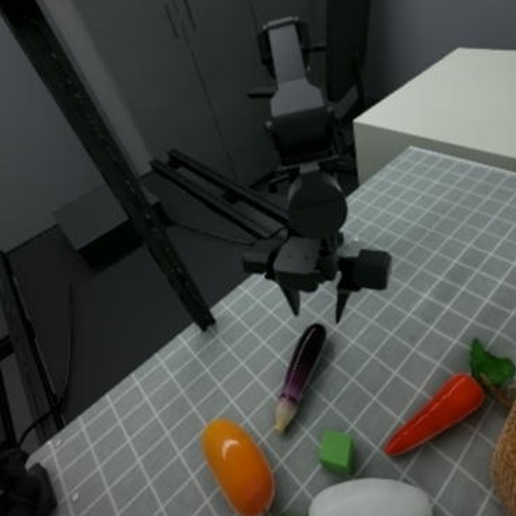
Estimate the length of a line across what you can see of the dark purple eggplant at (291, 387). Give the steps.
True size ~ 15.7 cm
Edge pixels: (275, 426), (319, 323)
Size in the image = sqrt((319 - 275)**2 + (426 - 323)**2) = 112 px
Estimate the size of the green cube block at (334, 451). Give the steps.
True size ~ 3.7 cm
Edge pixels: (320, 448), (352, 455)
Size in the image = sqrt((352 - 320)**2 + (455 - 448)**2) = 33 px
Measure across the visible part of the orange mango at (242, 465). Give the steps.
True size ~ 6.2 cm
Edge pixels: (215, 479), (264, 455)
Size in the image = sqrt((264 - 215)**2 + (479 - 455)**2) = 55 px
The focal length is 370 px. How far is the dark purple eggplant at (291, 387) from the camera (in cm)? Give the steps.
Distance from the camera = focal length * true size / size in the image = 370 * 15.7 / 112 = 51.9 cm
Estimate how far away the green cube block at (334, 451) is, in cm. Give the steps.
Distance from the camera = focal length * true size / size in the image = 370 * 3.7 / 33 = 41.5 cm
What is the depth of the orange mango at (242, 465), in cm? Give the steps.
Distance from the camera = focal length * true size / size in the image = 370 * 6.2 / 55 = 41.7 cm
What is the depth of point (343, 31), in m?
1.499
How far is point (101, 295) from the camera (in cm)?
83.3
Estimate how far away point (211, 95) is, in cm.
189.4
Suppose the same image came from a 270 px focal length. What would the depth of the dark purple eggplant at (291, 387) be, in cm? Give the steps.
Distance from the camera = focal length * true size / size in the image = 270 * 15.7 / 112 = 37.8 cm
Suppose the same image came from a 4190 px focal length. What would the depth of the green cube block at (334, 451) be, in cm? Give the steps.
Distance from the camera = focal length * true size / size in the image = 4190 * 3.7 / 33 = 469.8 cm
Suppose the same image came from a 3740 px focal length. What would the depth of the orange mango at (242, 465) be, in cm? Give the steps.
Distance from the camera = focal length * true size / size in the image = 3740 * 6.2 / 55 = 421.6 cm
